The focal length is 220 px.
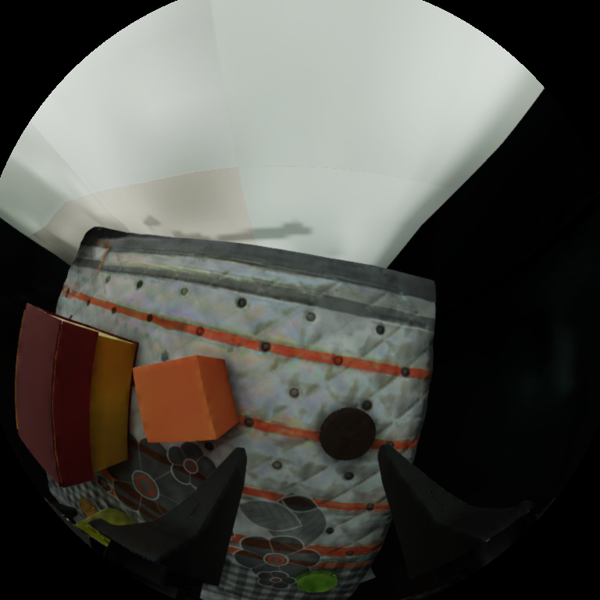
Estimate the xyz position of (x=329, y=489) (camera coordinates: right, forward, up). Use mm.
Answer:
(26, 148, -169)

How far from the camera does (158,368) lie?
12.7 cm

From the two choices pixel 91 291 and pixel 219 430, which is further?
pixel 91 291

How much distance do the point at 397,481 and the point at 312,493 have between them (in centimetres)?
13.0

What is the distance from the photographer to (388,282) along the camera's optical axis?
0.676ft

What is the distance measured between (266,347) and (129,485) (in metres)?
0.244

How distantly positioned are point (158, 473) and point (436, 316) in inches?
22.08

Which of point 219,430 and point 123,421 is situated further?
point 123,421

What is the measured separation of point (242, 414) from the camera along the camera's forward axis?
170mm

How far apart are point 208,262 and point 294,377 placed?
0.141 m

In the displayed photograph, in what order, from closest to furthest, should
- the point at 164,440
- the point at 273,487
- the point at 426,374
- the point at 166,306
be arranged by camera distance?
the point at 164,440 < the point at 273,487 < the point at 426,374 < the point at 166,306

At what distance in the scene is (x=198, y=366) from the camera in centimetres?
12.9

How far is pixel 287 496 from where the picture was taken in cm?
14.6

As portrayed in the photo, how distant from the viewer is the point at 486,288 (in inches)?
10.96

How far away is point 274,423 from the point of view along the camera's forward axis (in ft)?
0.555

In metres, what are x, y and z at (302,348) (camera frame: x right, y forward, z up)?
(0.002, 0.189, -0.042)

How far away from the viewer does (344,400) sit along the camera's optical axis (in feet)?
0.574

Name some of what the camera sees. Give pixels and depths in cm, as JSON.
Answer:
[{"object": "box", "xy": [92, 402], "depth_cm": 11.7}, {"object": "dark brown round biscuit", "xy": [346, 441], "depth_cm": 15.4}, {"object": "orange block", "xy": [188, 385], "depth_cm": 12.4}]
